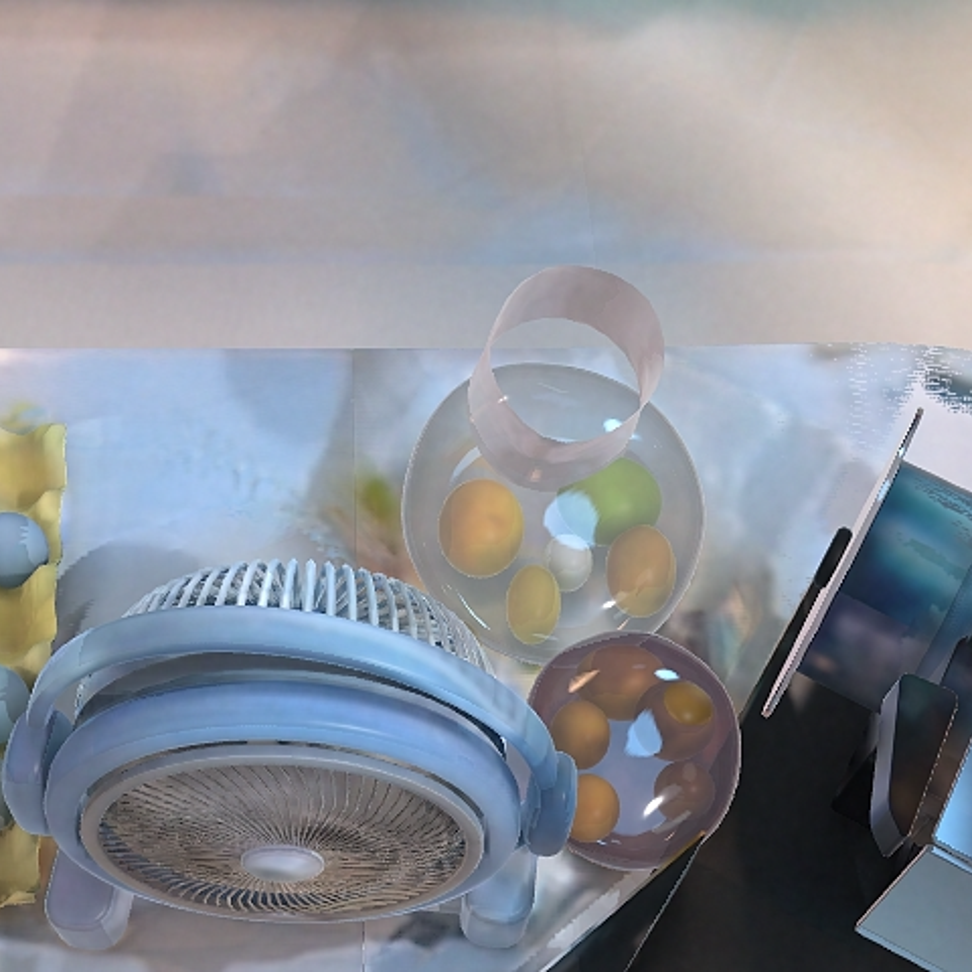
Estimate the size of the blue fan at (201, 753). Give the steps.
Actual span ≈ 25.0 cm
Edges: (4, 755), (562, 752)
Span in pixels = sqrt((562 - 4)^2 + (755 - 752)^2) = 558 px
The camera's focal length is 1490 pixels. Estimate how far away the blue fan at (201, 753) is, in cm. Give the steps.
Depth = focal length * actual span / span in pixels = 1490 * 25.0 / 558 = 66.8 cm
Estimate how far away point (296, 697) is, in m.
0.613
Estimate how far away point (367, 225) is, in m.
2.090
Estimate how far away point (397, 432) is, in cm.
96.2
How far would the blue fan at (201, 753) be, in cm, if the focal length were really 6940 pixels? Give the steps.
Depth = focal length * actual span / span in pixels = 6940 * 25.0 / 558 = 310.9 cm
